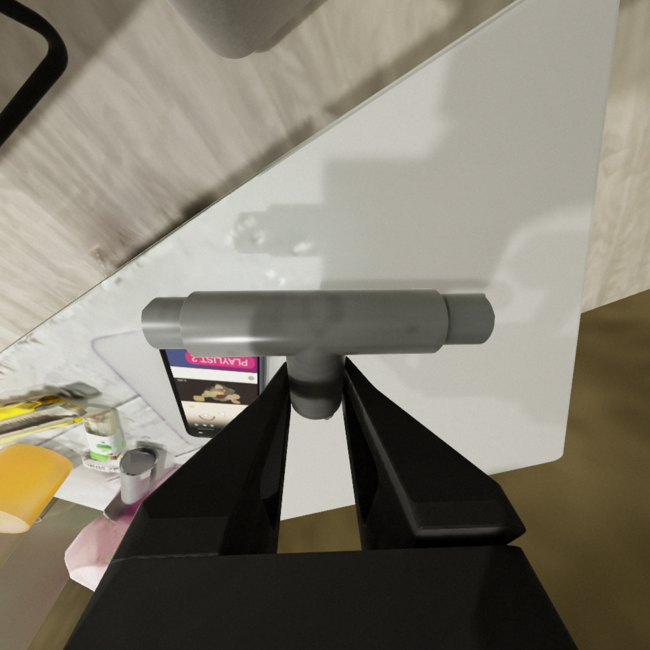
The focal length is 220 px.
Estimate the distance between the camera and the small grey tee @ (x=339, y=314).
Answer:
~0.076 metres
the spot at (x=289, y=319) or the spot at (x=5, y=5) nearer to camera
Answer:
the spot at (x=289, y=319)
Compared to the spot at (x=302, y=358), how much farther from the lens is the spot at (x=170, y=368)?
Answer:
~0.081 metres
